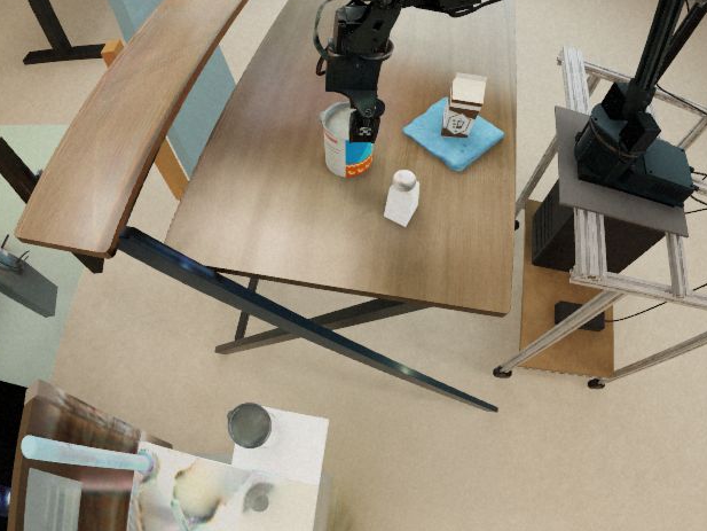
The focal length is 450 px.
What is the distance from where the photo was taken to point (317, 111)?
0.640 meters

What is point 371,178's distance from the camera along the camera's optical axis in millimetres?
589

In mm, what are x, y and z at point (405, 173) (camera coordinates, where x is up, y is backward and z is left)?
(105, -502, -57)

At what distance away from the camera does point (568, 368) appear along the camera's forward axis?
1015 mm

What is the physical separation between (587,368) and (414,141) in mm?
784

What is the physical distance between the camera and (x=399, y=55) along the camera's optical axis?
2.281 feet

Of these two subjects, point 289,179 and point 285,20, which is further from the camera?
point 285,20

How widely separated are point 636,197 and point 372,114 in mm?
450

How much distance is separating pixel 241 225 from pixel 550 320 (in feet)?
2.784

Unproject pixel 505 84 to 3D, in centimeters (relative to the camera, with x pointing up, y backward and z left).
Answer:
(30.6, -67.2, -24.3)

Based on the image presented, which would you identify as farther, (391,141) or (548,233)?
(548,233)

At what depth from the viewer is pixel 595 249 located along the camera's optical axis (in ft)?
1.794

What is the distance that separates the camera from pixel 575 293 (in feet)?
3.607

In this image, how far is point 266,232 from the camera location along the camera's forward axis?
1.827 ft

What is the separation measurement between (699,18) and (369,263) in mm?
696

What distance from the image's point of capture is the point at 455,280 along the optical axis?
528 mm

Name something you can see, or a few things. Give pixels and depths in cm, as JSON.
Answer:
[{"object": "white salt shaker", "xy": [397, 208], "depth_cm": 53.6}, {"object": "blue cloth", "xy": [478, 134], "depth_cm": 60.8}]

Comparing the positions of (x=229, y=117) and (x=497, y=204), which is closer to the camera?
(x=497, y=204)
